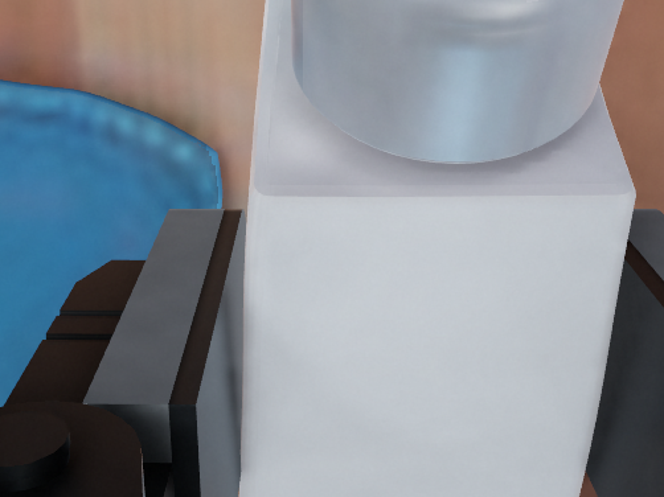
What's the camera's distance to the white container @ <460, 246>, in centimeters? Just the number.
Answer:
6.8
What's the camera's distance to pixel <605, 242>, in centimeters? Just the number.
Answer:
6.7
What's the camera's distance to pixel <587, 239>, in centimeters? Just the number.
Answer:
6.7
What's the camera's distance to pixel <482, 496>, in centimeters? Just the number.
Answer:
8.9
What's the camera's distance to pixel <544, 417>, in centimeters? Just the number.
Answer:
8.1
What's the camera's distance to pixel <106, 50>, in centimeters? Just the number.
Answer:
14.7
